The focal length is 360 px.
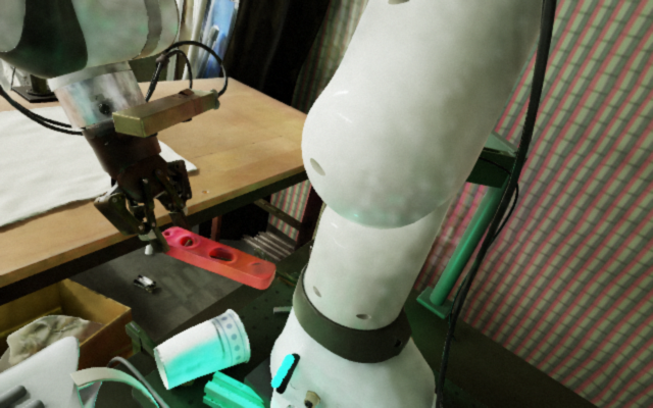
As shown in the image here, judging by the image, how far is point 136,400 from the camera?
41.9cm

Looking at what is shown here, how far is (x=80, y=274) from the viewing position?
1.477 metres

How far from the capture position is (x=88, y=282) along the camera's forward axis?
145.7 cm

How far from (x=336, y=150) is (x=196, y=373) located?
354mm

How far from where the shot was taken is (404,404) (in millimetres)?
366

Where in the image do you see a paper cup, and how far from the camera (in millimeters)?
(188, 356), 413 millimeters

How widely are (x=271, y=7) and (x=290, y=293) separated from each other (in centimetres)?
114.6

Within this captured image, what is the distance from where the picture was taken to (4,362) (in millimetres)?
1003

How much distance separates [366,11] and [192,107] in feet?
0.905

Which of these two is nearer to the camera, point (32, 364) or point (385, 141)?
point (385, 141)

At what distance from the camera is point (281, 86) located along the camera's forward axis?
4.695ft

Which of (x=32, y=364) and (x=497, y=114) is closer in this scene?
(x=497, y=114)

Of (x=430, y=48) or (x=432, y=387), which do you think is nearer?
(x=430, y=48)

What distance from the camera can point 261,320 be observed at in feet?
1.793

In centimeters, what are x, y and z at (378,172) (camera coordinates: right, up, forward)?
(2.7, 1.6, 18.9)

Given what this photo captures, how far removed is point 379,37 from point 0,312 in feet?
4.447

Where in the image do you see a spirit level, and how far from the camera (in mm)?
(259, 275), 477 mm

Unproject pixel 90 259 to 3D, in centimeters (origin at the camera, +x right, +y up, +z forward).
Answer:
(-36.3, -8.5, 55.5)

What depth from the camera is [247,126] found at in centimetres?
97.4
